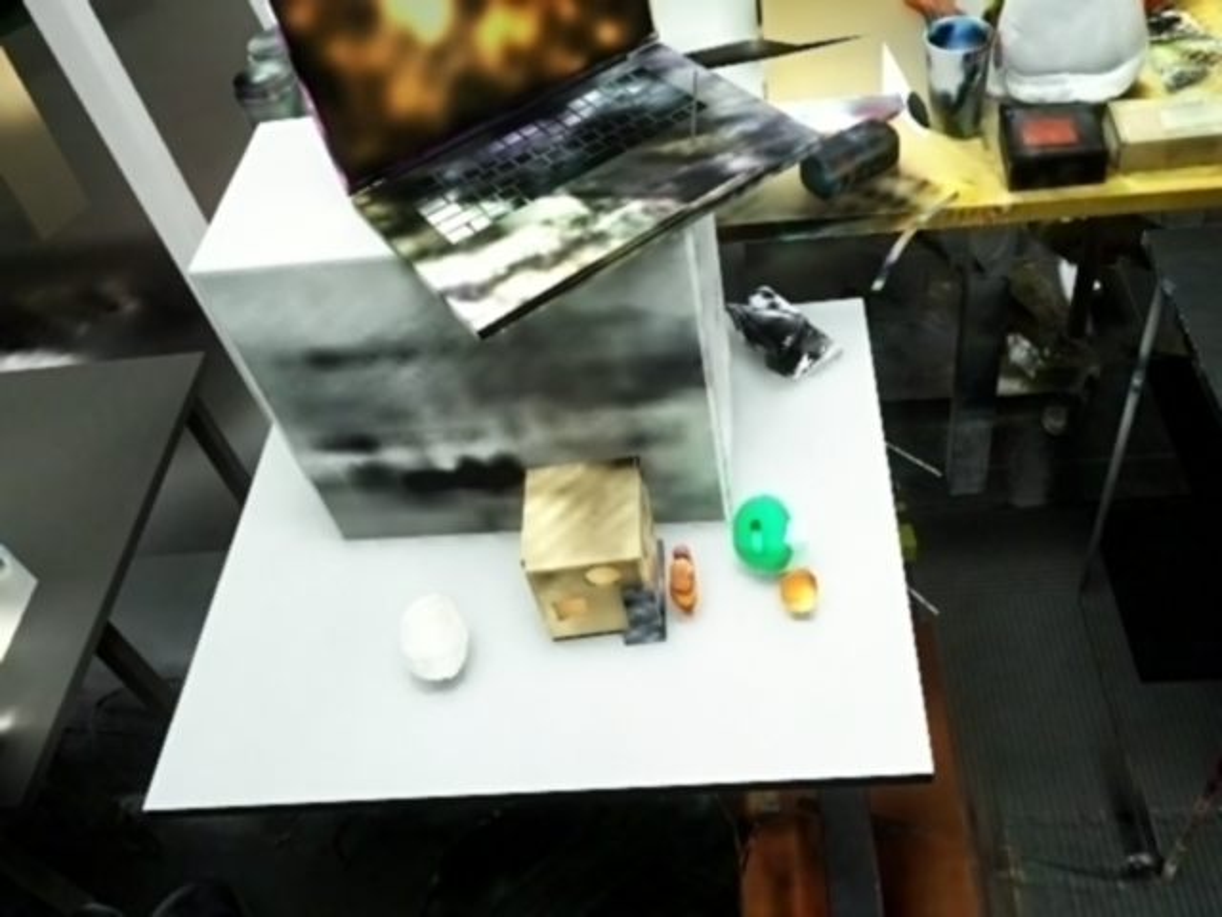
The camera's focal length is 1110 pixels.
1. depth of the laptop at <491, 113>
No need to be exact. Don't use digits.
Four feet
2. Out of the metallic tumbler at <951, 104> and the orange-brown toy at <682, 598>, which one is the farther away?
The metallic tumbler
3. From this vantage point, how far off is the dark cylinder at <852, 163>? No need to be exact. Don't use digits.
Five feet
